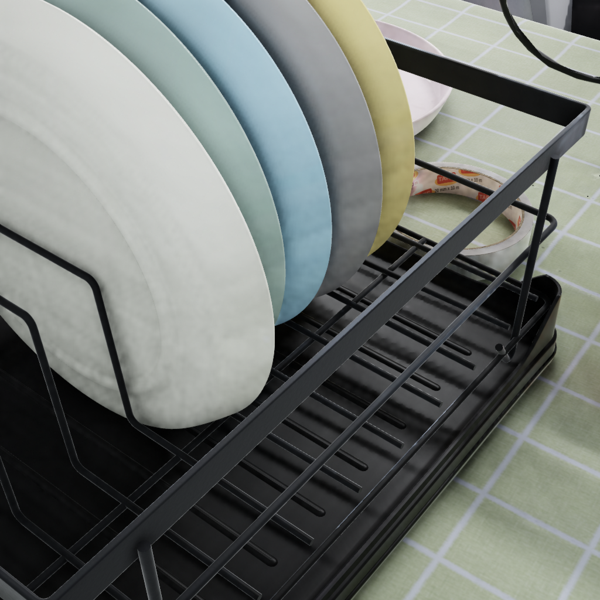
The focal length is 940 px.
**Question:** How far does pixel (x=207, y=464) lie from the point of view of this shot?
(A) 5.7 inches
(B) 9.6 inches
**Answer:** B

**Question:** Identify the one closer to the camera: pixel (x=110, y=191) or pixel (x=258, y=402).
(A) pixel (x=110, y=191)
(B) pixel (x=258, y=402)
**Answer:** A

**Question:** how far away is pixel (x=543, y=491) from pixel (x=159, y=378)
(A) 12.6 inches
(B) 6.7 inches
(C) 3.6 inches
(D) 23.7 inches
**Answer:** B

